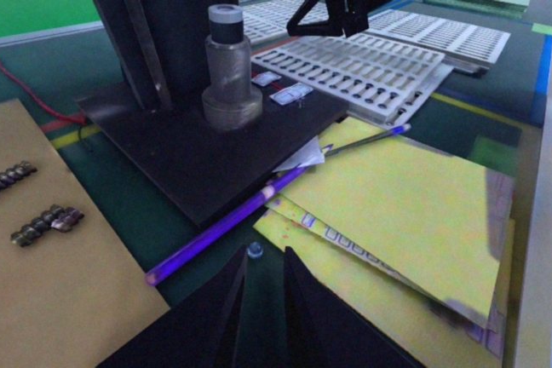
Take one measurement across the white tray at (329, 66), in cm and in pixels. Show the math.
Real size ~ 21.8 cm
Opposite edges: (265, 50), (416, 88)
Size in the image = sqrt((416 - 265)**2 + (88 - 50)**2) = 156 px
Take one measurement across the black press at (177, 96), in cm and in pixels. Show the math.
Real size ~ 13.8 cm
Opposite edges: (123, 152), (243, 31)
Size in the image = sqrt((243 - 123)**2 + (152 - 31)**2) = 170 px
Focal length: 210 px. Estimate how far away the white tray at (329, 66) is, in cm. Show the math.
Depth = focal length * real size / size in the image = 210 * 21.8 / 156 = 29.3 cm
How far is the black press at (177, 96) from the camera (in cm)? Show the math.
Depth = focal length * real size / size in the image = 210 * 13.8 / 170 = 17.0 cm
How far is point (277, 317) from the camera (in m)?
0.123
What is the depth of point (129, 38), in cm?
17.6
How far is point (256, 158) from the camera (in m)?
0.181
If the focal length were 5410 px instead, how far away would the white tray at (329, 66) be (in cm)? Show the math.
Depth = focal length * real size / size in the image = 5410 * 21.8 / 156 = 756.0 cm
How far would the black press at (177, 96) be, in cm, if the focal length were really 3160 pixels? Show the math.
Depth = focal length * real size / size in the image = 3160 * 13.8 / 170 = 256.5 cm
